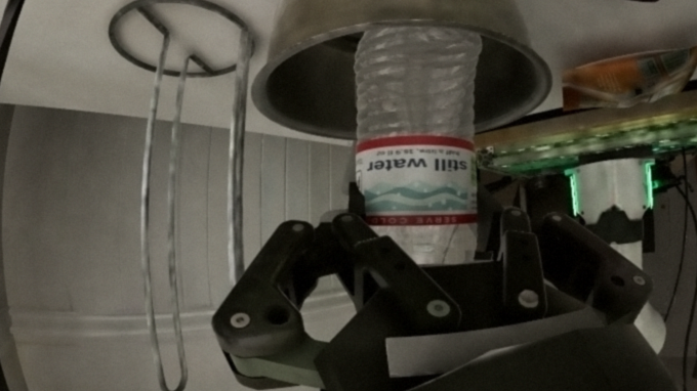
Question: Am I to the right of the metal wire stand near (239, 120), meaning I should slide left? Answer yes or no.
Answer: yes

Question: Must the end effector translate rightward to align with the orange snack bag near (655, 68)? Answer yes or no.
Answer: yes

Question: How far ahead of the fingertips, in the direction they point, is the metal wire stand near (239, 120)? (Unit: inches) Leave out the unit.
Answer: 1.7

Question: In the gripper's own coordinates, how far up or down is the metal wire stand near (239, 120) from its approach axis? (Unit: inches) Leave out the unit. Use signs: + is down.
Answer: -1.3

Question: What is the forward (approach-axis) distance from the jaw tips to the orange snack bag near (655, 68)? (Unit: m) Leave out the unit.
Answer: 0.035

